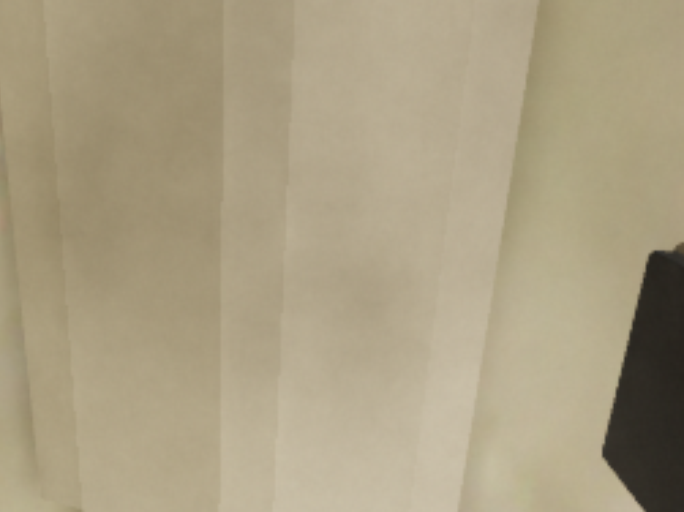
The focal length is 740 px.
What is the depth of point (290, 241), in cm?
11.7
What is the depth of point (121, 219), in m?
0.120
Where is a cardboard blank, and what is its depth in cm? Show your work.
Position in the image: (175, 279)
Edge pixels: (13, 235), (501, 235)
Span in the image = 501 - 13 = 488 px
Actual span ≈ 8.2 cm
Depth = focal length * actual span / span in the image = 740 * 8.2 / 488 = 12.4 cm
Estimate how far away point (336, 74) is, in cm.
10.8
